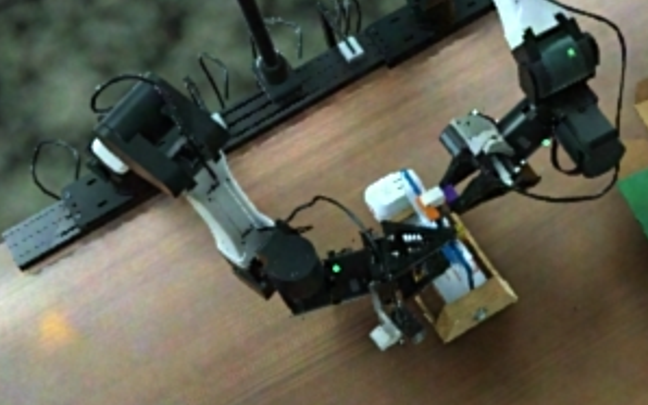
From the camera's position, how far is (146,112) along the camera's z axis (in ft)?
3.91

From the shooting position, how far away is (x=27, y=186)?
249.0cm

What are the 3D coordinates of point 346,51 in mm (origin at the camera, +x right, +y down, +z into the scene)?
(33, -222, 1597)

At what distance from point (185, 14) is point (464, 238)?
1388mm

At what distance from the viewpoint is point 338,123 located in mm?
1588

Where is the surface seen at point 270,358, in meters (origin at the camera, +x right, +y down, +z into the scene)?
(-0.069, 0.202, 1.459)

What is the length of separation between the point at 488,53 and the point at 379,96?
174 millimetres

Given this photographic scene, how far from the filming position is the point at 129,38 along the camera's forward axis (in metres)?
2.62

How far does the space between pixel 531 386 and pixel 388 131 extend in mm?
414

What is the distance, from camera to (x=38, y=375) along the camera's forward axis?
4.921 feet

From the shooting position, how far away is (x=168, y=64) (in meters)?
2.57

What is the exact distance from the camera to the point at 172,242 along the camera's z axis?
5.085ft

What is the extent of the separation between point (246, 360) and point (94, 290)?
0.796 ft

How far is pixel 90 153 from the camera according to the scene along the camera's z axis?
56.88 inches

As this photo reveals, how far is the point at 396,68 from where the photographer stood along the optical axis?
161.1cm

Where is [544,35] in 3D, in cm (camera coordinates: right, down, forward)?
(24.4, -18.4, 118.9)
